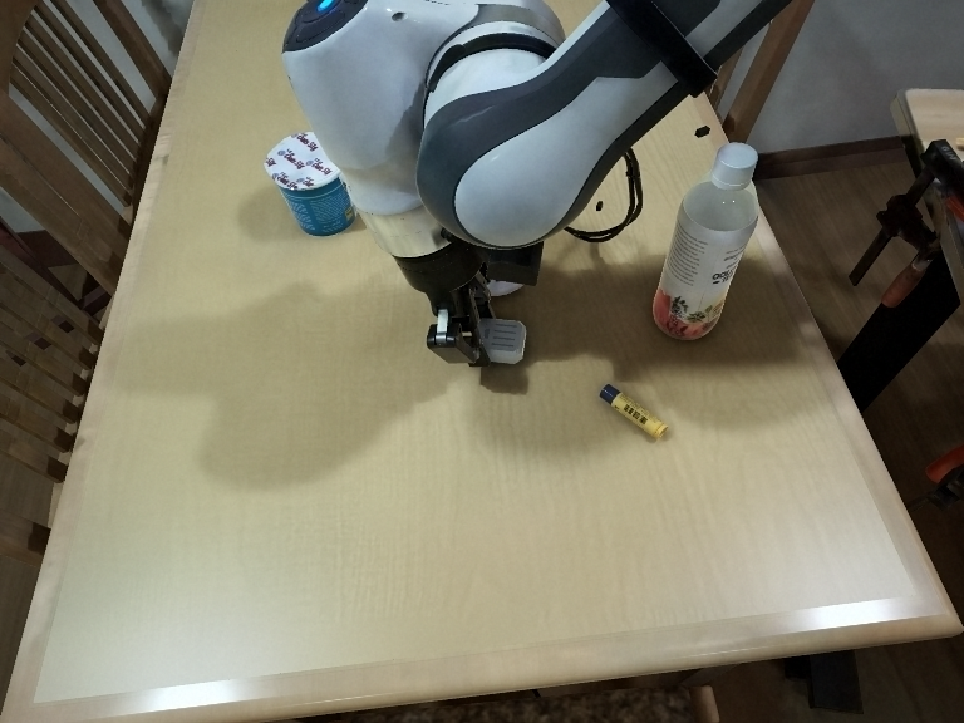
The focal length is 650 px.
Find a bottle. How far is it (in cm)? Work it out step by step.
Location: (727, 227)
Endpoints: (669, 247), (736, 266)
Size in the image = √((736 − 669)² + (266 − 247)²) = 70 px
Real size ≈ 6.1 cm
Distance = focal length × real size ÷ size in the image = 650 × 6.1 ÷ 70 = 56.6 cm
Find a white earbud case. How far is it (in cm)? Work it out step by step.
Location: (511, 334)
Endpoints: (498, 362), (503, 320)
Size in the image = √((503 − 498)² + (362 − 320)²) = 42 px
Real size ≈ 4.4 cm
Distance = focal length × real size ÷ size in the image = 650 × 4.4 ÷ 42 = 68.1 cm
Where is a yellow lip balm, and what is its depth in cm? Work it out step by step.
Location: (638, 418)
Endpoints: (615, 398), (663, 433)
Size in the image = √((663 − 615)² + (433 − 398)²) = 59 px
Real size ≈ 5.4 cm
Distance = focal length × real size ÷ size in the image = 650 × 5.4 ÷ 59 = 59.5 cm
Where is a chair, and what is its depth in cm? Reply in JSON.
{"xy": [151, 73], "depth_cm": 128.0}
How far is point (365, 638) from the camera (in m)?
0.521
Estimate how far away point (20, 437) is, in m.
1.529
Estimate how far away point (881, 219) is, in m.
0.870
